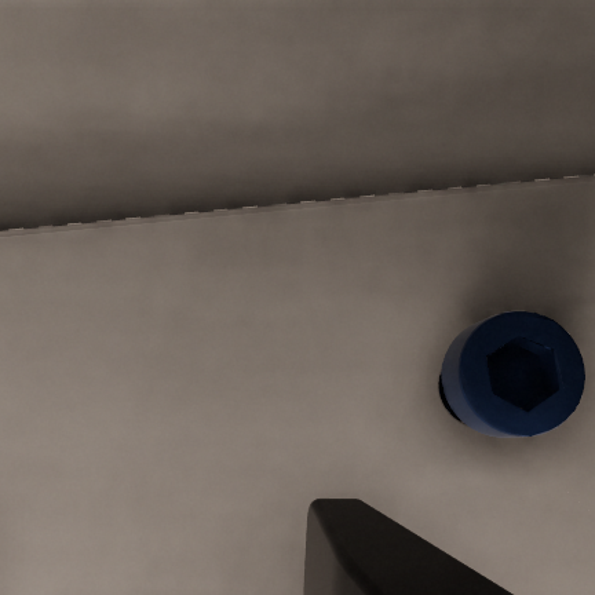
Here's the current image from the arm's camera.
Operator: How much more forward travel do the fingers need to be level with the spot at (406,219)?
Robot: The spot at (406,219): 5 cm.
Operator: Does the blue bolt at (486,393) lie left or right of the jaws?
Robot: Right, no doubt.
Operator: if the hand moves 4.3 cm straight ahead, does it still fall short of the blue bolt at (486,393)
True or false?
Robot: False.
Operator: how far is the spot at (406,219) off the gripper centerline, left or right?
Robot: From here, 3 cm to the right.
